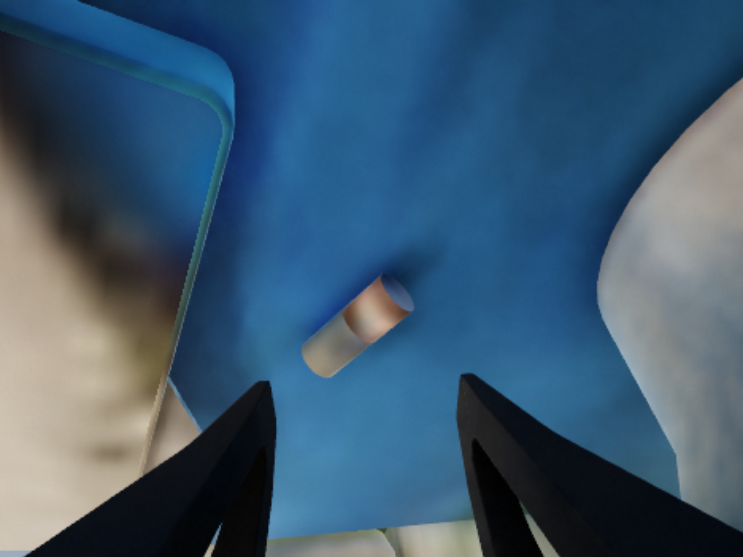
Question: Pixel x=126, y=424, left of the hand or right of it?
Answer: left

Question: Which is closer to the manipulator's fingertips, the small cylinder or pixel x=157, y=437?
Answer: the small cylinder

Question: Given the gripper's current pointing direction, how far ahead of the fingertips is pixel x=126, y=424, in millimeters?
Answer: about 12 mm

